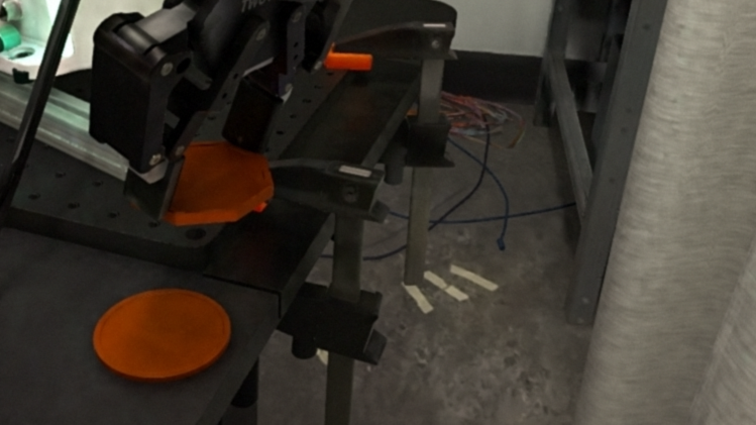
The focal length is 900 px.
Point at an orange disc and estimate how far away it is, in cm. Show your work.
Location: (160, 343)
Opposite edges: (94, 335), (229, 335)
Size in pixels = 229 − 94 = 135 px
True size ≈ 6.6 cm
Depth = focal length × true size / size in pixels = 900 × 6.6 / 135 = 44.0 cm
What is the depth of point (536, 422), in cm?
157.2
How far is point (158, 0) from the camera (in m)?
0.58
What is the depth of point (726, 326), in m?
0.70
